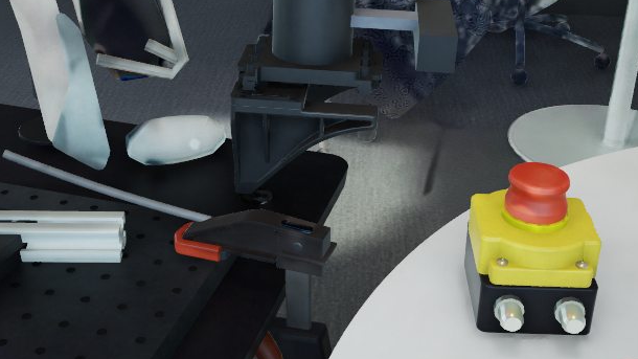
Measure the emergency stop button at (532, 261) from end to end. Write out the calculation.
Actual size ≈ 10.5 cm
Edge pixels: (530, 333), (535, 162)
Apparent size = √((535 - 530)² + (333 - 162)²) = 171 px
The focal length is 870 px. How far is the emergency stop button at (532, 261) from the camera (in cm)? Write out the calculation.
Depth = focal length × actual size / apparent size = 870 × 10.5 / 171 = 53.4 cm
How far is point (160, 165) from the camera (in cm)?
72.3
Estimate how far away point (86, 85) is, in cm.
62.5
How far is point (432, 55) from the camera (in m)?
0.569
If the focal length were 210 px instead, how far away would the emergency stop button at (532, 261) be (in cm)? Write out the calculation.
Depth = focal length × actual size / apparent size = 210 × 10.5 / 171 = 12.9 cm
